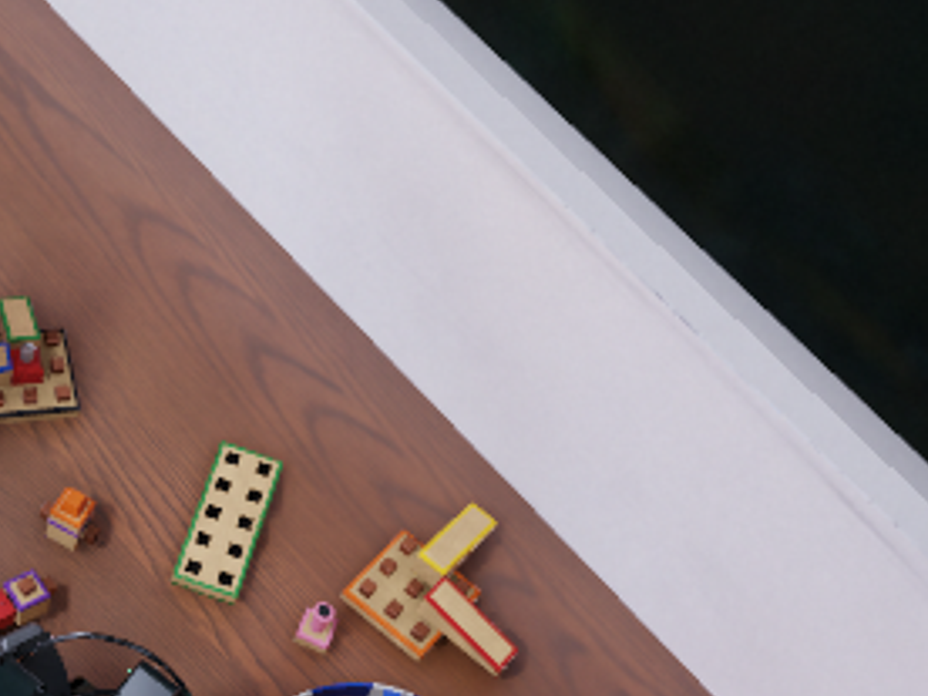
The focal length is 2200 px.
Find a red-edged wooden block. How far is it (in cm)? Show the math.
Location: (455, 616)
Endpoints: (430, 591), (504, 665)
Size in the image = sqrt((504 - 430)**2 + (665 - 591)**2) = 105 px
Real size ~ 9.6 cm
Distance = focal length * real size / size in the image = 2200 * 9.6 / 105 = 201.1 cm
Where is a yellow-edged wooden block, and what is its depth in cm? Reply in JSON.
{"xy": [479, 526], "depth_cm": 211.4}
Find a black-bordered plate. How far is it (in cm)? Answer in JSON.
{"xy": [21, 408], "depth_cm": 211.9}
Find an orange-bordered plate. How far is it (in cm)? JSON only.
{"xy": [398, 593], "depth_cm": 207.7}
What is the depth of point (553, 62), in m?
1.910
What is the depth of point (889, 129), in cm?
165.1
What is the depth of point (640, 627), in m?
2.121
